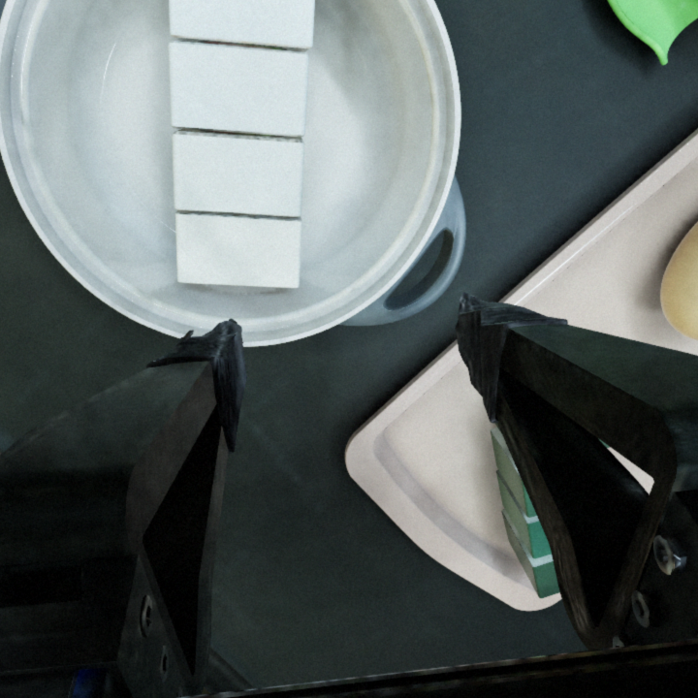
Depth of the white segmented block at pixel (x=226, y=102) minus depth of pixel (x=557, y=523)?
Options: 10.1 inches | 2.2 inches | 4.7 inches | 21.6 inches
2.2 inches
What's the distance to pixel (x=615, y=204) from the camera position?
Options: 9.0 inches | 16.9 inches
9.0 inches
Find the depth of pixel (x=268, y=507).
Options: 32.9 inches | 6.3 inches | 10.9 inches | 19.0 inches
10.9 inches
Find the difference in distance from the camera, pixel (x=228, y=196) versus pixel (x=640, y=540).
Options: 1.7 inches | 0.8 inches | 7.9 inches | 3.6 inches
3.6 inches
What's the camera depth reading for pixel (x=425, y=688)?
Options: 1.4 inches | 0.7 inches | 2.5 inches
2.5 inches
